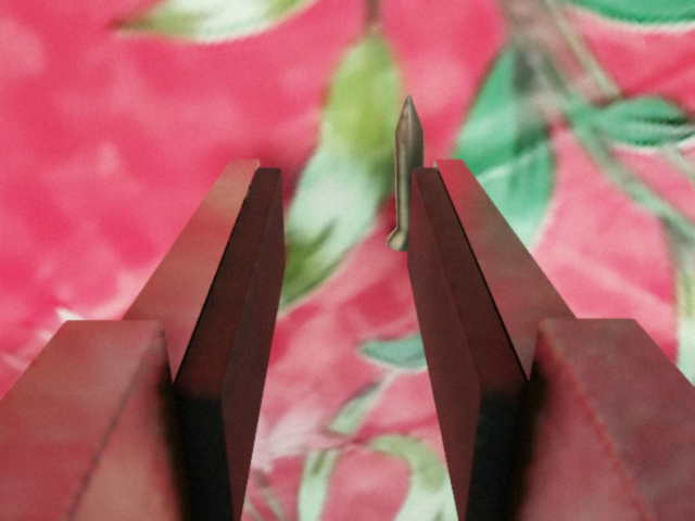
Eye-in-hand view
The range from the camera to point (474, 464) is 0.04 m.
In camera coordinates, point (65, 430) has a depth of 0.03 m.
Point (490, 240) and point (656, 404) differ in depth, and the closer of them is point (656, 404).
